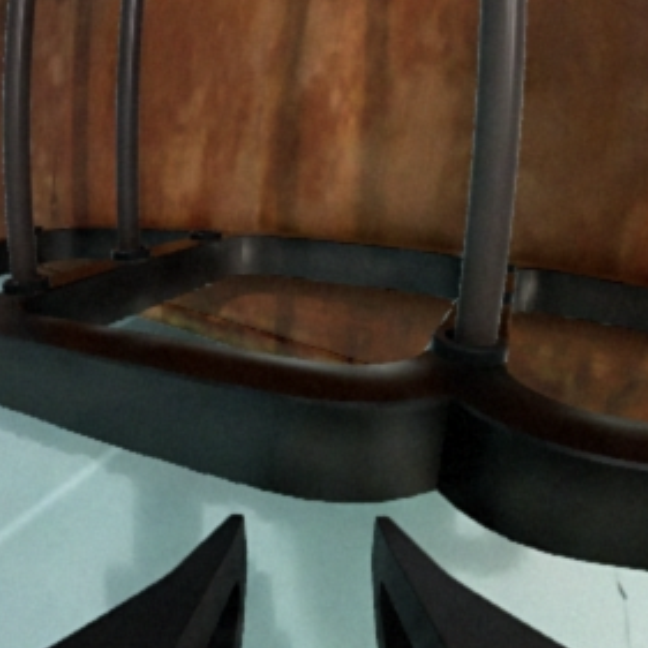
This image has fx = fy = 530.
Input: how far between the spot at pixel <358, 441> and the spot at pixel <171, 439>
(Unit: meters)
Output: approx. 0.040 m
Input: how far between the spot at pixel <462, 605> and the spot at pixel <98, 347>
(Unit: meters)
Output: approx. 0.092 m
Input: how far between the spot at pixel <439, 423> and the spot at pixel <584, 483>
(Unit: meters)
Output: approx. 0.029 m
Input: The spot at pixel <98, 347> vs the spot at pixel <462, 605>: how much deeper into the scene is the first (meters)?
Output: approx. 0.048 m
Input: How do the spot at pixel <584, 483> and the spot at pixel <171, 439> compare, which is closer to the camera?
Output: the spot at pixel <584, 483>
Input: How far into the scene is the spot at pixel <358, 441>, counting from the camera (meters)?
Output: approx. 0.092 m
